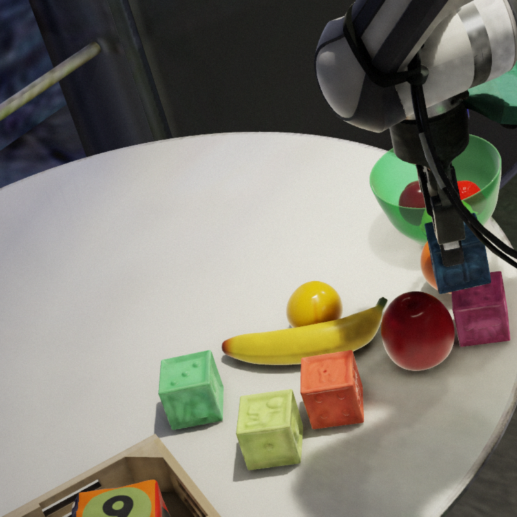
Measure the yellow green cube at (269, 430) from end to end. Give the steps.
True span: about 7.3 cm
Opposite edges: (264, 392), (274, 466)
Span in pixels = sqrt((274 - 264)^2 + (466 - 392)^2) = 75 px
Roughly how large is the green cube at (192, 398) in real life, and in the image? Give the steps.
True span: about 7.3 cm
Opposite edges: (184, 355), (197, 425)
Span in pixels = sqrt((197 - 184)^2 + (425 - 355)^2) = 71 px
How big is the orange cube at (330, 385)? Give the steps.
True span: about 7.3 cm
Opposite edges: (326, 353), (336, 425)
Span in pixels = sqrt((336 - 326)^2 + (425 - 353)^2) = 73 px
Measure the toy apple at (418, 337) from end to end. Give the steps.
True span: about 8.1 cm
Opposite edges: (418, 291), (418, 370)
Span in pixels = 370 - 291 = 79 px
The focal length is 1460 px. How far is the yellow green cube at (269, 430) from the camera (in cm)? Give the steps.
Distance from the camera = focal length * true span / span in pixels = 1460 * 7.3 / 75 = 142.1 cm
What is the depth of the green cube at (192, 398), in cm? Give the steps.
Distance from the camera = focal length * true span / span in pixels = 1460 * 7.3 / 71 = 150.1 cm
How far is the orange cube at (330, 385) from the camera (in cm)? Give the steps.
Distance from the camera = focal length * true span / span in pixels = 1460 * 7.3 / 73 = 146.0 cm
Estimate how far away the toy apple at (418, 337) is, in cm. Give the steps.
Distance from the camera = focal length * true span / span in pixels = 1460 * 8.1 / 79 = 149.7 cm
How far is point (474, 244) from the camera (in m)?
1.453
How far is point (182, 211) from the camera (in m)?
1.830
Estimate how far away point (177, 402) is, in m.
1.485
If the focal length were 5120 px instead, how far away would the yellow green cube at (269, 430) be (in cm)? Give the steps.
Distance from the camera = focal length * true span / span in pixels = 5120 * 7.3 / 75 = 498.3 cm
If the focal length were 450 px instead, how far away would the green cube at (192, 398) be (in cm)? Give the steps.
Distance from the camera = focal length * true span / span in pixels = 450 * 7.3 / 71 = 46.3 cm
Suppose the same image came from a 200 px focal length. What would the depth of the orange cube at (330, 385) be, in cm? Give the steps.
Distance from the camera = focal length * true span / span in pixels = 200 * 7.3 / 73 = 20.0 cm
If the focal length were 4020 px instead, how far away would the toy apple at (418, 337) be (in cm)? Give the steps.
Distance from the camera = focal length * true span / span in pixels = 4020 * 8.1 / 79 = 412.2 cm
